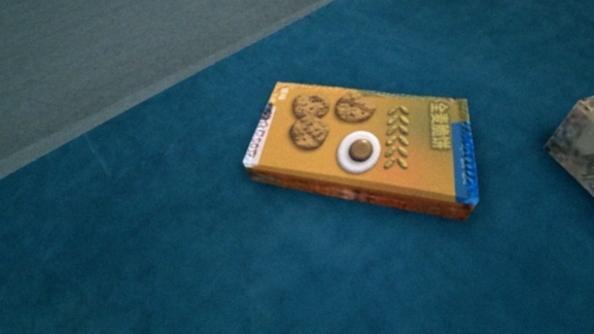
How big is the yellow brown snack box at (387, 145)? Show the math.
Actual size ≈ 14.9 cm
Opposite edges: (259, 121), (475, 162)
Size in pixels = √((475 − 259)² + (162 − 121)²) = 220 px
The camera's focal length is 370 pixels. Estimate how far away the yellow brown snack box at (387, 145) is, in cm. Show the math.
Depth = focal length × actual size / size in pixels = 370 × 14.9 / 220 = 25.1 cm
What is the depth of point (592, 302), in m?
0.19
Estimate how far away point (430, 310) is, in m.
0.20
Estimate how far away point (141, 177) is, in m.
0.27
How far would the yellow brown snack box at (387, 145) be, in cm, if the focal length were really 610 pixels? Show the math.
Depth = focal length × actual size / size in pixels = 610 × 14.9 / 220 = 41.3 cm
